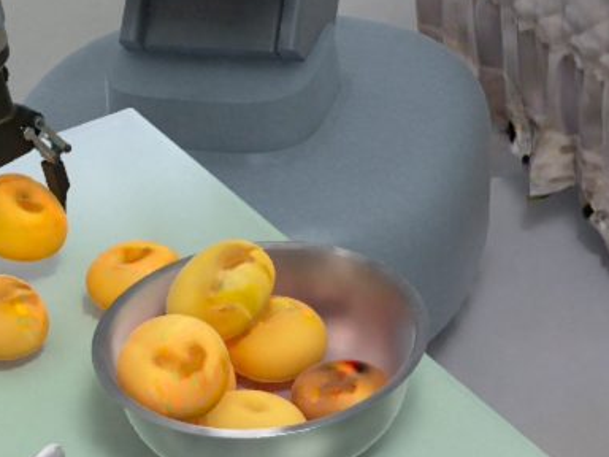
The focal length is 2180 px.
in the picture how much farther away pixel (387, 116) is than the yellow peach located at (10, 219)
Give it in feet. 1.7 ft
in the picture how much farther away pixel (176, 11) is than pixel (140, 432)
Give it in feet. 2.4 ft
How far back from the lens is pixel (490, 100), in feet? 8.9 ft
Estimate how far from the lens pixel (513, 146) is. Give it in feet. 8.9 ft
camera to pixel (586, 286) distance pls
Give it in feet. 8.5 ft
